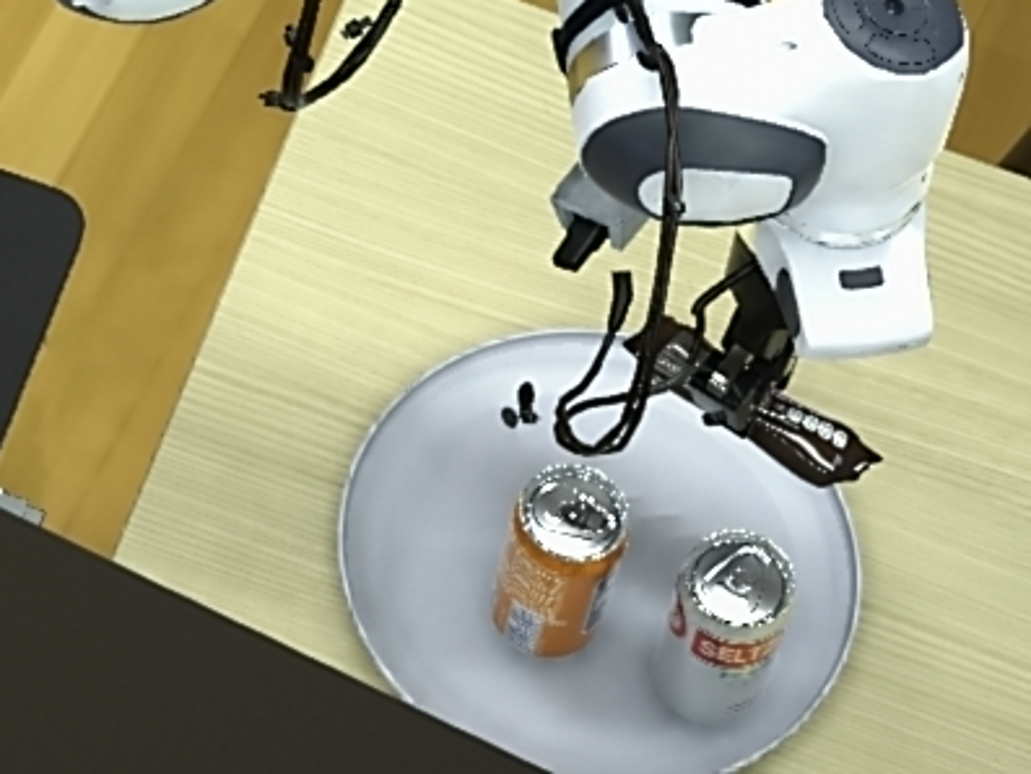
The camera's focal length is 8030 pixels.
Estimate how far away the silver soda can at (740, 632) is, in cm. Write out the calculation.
Physical span: about 5.8 cm
Edges: (667, 608), (781, 646)
Apparent span = sqrt((781 - 667)^2 + (646 - 608)^2) = 120 px
Depth = focal length * physical span / apparent span = 8030 * 5.8 / 120 = 388.1 cm
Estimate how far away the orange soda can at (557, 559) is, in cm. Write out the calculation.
Physical span: about 5.7 cm
Edges: (504, 543), (615, 578)
Apparent span = sqrt((615 - 504)^2 + (578 - 543)^2) = 116 px
Depth = focal length * physical span / apparent span = 8030 * 5.7 / 116 = 394.6 cm
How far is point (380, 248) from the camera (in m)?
4.15
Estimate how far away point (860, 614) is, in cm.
404.4
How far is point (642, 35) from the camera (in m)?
3.68
